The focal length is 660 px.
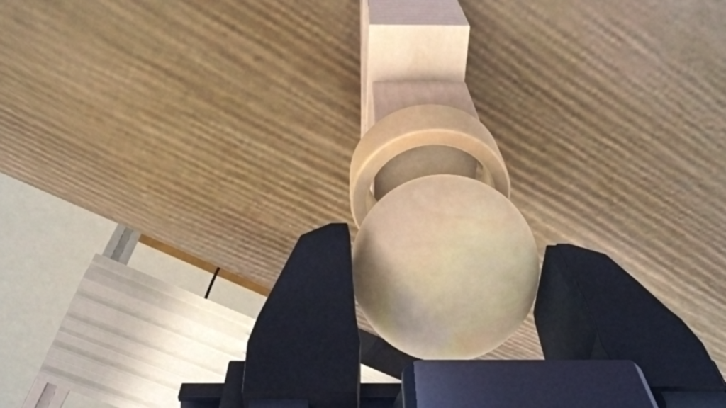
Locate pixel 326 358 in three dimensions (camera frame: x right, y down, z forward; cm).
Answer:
(-0.6, 2.5, 10.6)

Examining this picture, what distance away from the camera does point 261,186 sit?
0.29 meters

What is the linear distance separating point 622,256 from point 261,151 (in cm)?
17.6

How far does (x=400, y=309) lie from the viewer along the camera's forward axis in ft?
0.44

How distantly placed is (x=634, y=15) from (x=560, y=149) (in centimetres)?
6.0

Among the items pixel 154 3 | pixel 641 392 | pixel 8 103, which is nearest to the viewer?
pixel 641 392

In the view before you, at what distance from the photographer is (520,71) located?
0.863 feet

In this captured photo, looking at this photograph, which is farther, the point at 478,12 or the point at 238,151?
the point at 238,151

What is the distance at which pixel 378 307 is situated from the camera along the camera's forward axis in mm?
138

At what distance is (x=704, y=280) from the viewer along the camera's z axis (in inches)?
12.70

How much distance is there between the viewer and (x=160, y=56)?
258mm

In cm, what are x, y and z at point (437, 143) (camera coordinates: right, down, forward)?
(1.8, -1.5, 16.2)

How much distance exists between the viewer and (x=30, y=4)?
0.807ft

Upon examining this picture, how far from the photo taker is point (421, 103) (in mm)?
187

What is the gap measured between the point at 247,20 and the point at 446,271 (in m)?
0.16

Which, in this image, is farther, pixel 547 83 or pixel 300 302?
pixel 547 83

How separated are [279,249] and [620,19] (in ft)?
0.57
